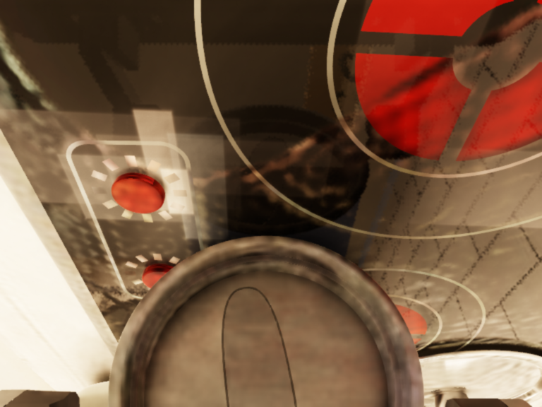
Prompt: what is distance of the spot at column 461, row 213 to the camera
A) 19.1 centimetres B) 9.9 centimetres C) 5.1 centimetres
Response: B

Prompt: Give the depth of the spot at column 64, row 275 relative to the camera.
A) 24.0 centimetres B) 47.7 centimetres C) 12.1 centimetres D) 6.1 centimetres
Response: C

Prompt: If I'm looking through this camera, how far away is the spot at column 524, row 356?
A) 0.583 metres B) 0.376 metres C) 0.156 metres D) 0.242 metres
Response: C

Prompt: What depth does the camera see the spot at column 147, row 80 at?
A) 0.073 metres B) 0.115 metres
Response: A

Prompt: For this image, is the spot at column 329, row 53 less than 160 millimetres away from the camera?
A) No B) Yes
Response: B

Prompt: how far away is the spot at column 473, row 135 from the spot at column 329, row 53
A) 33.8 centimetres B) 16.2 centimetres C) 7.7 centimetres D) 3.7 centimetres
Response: D

